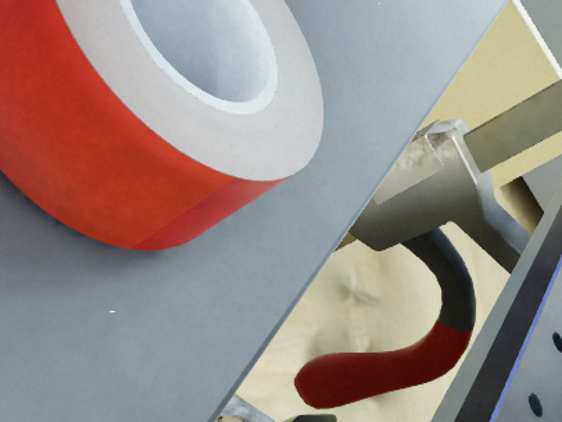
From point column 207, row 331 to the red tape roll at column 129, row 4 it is 2 inches.
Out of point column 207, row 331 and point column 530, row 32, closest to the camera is point column 207, row 331.
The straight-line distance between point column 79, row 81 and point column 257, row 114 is 1 inch.
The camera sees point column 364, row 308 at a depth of 58 inches.
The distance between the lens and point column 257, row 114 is 5 inches.
